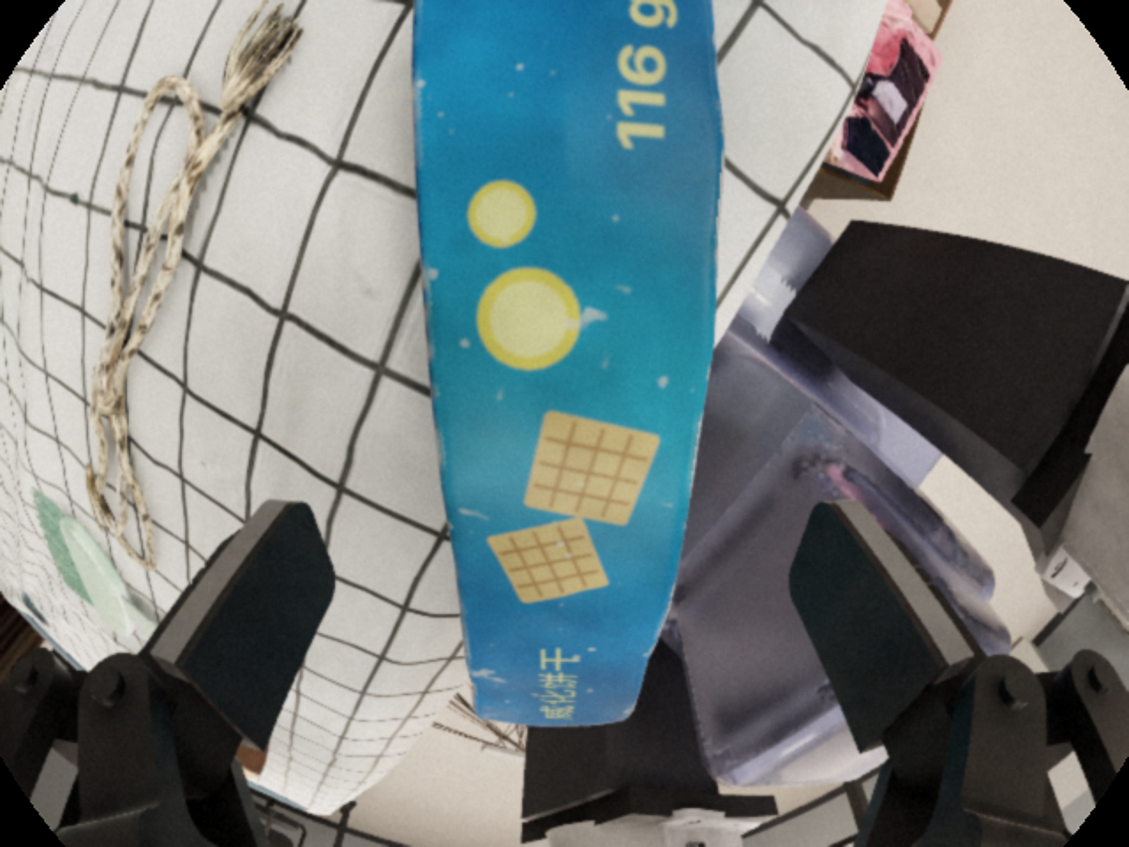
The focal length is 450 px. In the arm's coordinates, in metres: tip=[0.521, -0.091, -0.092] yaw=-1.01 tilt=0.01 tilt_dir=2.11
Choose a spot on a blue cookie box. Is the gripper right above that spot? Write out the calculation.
Blue cookie box: at (600, 217)
Going straight down, the gripper lands at: (561, 506)
Offset right in the image ≈ 0.006 m
Offset up in the image ≈ 0.051 m
Image right, in the arm's axes = (cos(yaw), sin(yaw)) = (cos(-1.01), sin(-1.01)) = (0.532, -0.847)
Image up, in the arm's axes = (-sin(yaw), cos(yaw)) = (0.847, 0.532)
Move = offset right × image right + offset up × image up = 0.006 × (0.532, -0.847) + 0.051 × (0.847, 0.532) = (0.046, 0.022) m
New position = tip + move = (0.521, -0.091) + (0.046, 0.022) = (0.567, -0.069) m
Distance to move = √(0.046² + 0.022²) = 0.051 m
Lined up (within 0.02 m)? 0.051 ≥ 0.02, so no
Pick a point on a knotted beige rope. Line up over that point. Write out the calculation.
Knotted beige rope: at (239, 71)
Going straight down, the gripper lands at: (561, 506)
Offset right in the image ≈ -0.089 m
Offset up in the image ≈ 0.106 m
Image right, in the arm's axes = (cos(yaw), sin(yaw)) = (cos(-1.01), sin(-1.01)) = (0.532, -0.847)
Image up, in the arm's axes = (-sin(yaw), cos(yaw)) = (0.847, 0.532)
Move = offset right × image right + offset up × image up = -0.089 × (0.532, -0.847) + 0.106 × (0.847, 0.532) = (0.042, 0.132) m
New position = tip + move = (0.521, -0.091) + (0.042, 0.132) = (0.563, 0.041) m
Distance to move = √(0.042² + 0.132²) = 0.139 m
Lined up before the move (within 0.02 m)? 0.139 ≥ 0.02, so no
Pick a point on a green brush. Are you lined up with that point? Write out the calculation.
Green brush: at (113, 604)
Going straight down, the gripper lands at: (561, 506)
Offset right in the image ≈ -0.312 m
Offset up in the image ≈ -0.141 m
Image right, in the arm's axes = (cos(yaw), sin(yaw)) = (cos(-1.01), sin(-1.01)) = (0.532, -0.847)
Image up, in the arm's axes = (-sin(yaw), cos(yaw)) = (0.847, 0.532)
Move = offset right × image right + offset up × image up = -0.312 × (0.532, -0.847) + (-0.141) × (0.847, 0.532) = (-0.285, 0.189) m
New position = tip + move = (0.521, -0.091) + (-0.285, 0.189) = (0.236, 0.098) m
Distance to move = √((-0.285)² + 0.189²) = 0.342 m
Lined up (within 0.02 m)? 0.342 ≥ 0.02, so no
